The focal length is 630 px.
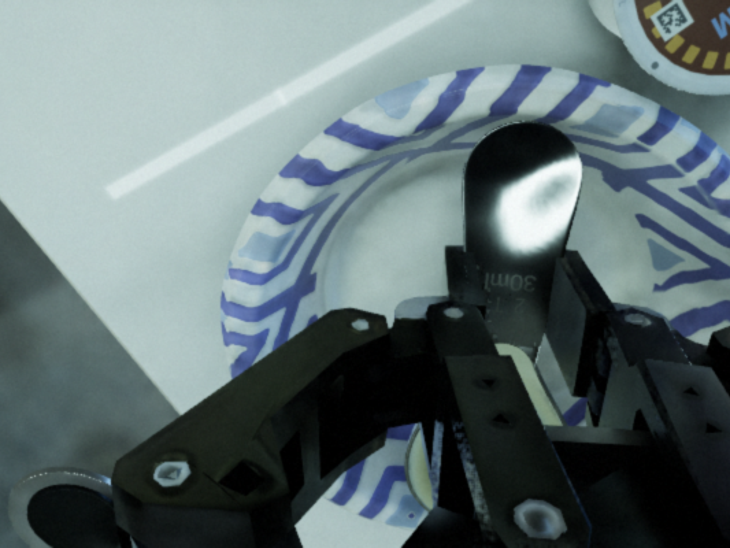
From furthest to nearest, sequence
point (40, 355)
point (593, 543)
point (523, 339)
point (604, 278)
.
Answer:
1. point (40, 355)
2. point (604, 278)
3. point (523, 339)
4. point (593, 543)

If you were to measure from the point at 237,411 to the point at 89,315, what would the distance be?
1.192ft

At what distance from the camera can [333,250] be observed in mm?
196

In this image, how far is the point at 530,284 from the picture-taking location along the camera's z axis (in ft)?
0.527

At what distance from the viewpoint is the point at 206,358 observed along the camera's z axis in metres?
0.225

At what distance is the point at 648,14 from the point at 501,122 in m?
0.038

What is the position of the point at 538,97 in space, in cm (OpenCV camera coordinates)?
(3.9, -3.9, 14.1)

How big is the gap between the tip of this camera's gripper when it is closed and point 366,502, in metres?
0.085

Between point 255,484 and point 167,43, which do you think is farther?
point 167,43

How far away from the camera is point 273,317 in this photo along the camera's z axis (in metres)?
0.180

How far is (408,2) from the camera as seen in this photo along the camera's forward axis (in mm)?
168

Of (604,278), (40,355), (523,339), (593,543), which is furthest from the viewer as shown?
(40,355)

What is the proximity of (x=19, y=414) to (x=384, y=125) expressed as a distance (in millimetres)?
430

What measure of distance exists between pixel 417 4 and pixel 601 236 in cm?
8.8

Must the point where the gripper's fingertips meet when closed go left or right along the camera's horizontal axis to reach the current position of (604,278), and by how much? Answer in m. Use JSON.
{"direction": "right", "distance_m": 0.039}

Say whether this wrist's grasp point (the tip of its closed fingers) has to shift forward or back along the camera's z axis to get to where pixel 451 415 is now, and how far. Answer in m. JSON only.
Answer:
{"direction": "back", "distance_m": 0.075}

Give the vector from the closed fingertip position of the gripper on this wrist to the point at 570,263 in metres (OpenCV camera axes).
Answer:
(0.013, -0.005, -0.015)

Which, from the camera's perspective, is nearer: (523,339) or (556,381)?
(523,339)

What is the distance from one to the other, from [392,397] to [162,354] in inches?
5.01

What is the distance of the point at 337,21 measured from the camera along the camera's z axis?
171mm

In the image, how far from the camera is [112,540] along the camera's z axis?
0.517 m

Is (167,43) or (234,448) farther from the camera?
(167,43)

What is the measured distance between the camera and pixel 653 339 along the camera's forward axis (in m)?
0.116

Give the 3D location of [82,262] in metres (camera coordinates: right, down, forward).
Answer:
(-0.093, -0.004, 0.209)

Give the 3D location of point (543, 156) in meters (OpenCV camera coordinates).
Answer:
(0.042, -0.028, 0.150)

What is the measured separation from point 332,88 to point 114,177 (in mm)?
73

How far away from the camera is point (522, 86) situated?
14.0 centimetres
